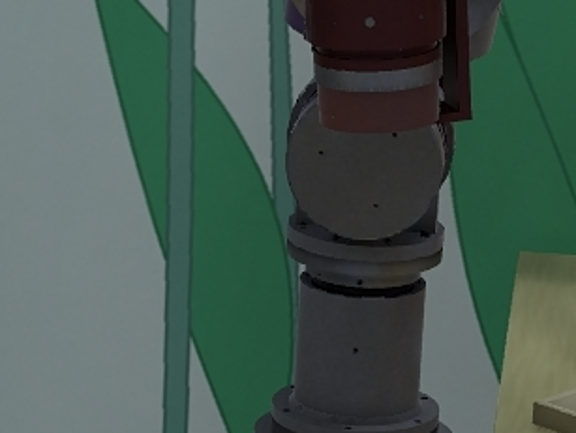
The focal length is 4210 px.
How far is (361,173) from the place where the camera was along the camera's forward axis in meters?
3.242

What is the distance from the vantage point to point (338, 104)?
2888mm

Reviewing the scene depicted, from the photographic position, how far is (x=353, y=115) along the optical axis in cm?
288.3

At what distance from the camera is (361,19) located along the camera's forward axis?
2855 millimetres

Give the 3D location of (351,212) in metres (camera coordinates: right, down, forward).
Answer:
(0.049, -0.003, 3.251)

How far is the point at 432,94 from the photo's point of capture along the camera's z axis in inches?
114.08

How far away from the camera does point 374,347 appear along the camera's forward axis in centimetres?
331.1

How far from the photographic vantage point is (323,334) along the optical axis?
3317mm

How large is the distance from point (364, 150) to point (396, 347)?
17.7 centimetres

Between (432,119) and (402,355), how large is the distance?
459 millimetres

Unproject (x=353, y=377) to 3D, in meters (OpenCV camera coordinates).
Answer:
(0.052, 0.127, 3.317)

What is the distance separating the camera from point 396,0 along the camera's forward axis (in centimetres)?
285.3

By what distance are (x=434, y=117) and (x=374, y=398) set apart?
471 millimetres

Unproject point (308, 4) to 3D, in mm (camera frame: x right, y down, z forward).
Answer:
(14, -145, 2884)

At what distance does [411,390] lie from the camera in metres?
3.345
